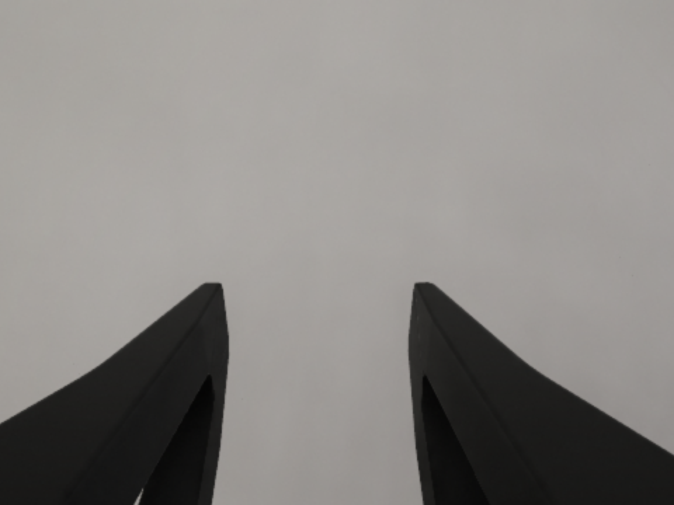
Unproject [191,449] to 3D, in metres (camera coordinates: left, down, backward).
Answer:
(0.020, 0.027, -0.086)

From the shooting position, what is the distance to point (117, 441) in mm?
53

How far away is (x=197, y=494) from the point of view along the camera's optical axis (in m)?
0.08

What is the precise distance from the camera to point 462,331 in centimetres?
7.6

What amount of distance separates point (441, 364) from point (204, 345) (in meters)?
0.03

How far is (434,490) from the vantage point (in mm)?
84

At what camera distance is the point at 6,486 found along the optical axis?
0.04m

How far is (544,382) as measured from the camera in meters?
0.06

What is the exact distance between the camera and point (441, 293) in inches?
3.57

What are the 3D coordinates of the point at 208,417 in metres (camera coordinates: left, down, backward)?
(0.018, 0.024, -0.088)

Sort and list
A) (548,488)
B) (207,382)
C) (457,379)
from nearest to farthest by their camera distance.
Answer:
(548,488)
(457,379)
(207,382)

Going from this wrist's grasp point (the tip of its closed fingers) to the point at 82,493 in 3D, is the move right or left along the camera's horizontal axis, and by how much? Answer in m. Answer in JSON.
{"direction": "left", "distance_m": 0.016}

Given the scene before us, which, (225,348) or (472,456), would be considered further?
(225,348)

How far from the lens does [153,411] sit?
0.06 m

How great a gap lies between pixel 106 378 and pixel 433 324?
0.131 ft

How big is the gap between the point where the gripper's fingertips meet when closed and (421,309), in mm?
19

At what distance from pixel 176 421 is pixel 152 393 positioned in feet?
0.03

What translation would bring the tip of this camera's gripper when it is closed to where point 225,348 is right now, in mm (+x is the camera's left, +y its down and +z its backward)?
(15, 6, 1)

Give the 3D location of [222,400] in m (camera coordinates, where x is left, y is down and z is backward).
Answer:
(0.018, 0.023, -0.097)

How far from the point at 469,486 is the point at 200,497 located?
0.04 m

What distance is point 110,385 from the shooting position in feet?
0.20

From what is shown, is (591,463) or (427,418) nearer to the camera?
(591,463)

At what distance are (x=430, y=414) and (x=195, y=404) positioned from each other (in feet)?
0.11

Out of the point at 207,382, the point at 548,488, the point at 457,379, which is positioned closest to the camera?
the point at 548,488

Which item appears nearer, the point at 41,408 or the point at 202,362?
the point at 41,408
